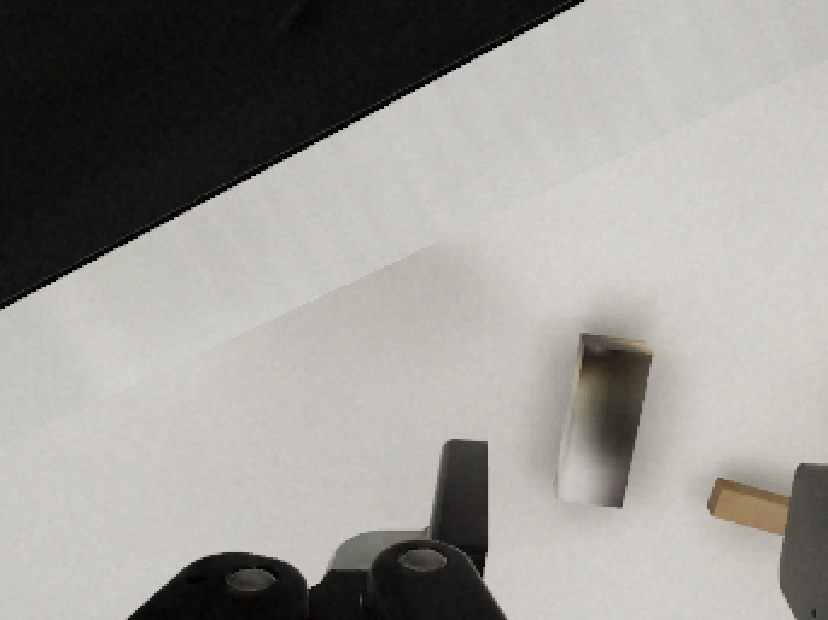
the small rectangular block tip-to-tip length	35 millimetres
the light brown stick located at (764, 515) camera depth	218 millimetres
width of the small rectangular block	14 millimetres
